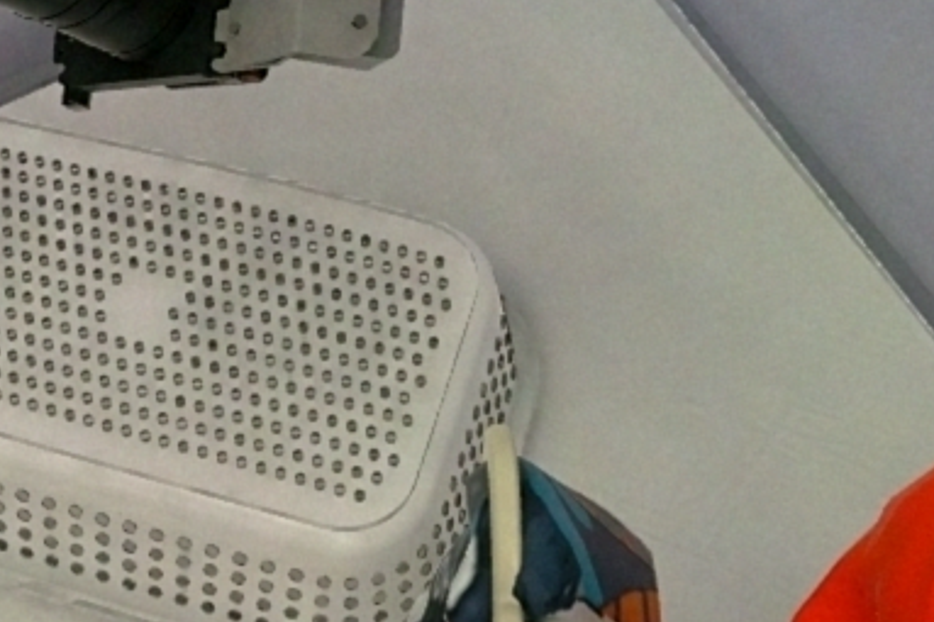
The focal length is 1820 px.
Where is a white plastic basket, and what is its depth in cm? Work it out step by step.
Location: (432, 454)
Opposite edges: (104, 617), (242, 168)
Size in pixels = √((242 − 104)² + (617 − 168)²) = 470 px
True size ≈ 23.3 cm
Depth = focal length × true size / size in pixels = 1820 × 23.3 / 470 = 90.2 cm
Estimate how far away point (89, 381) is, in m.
0.866
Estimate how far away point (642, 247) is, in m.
0.961
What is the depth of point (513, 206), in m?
0.983
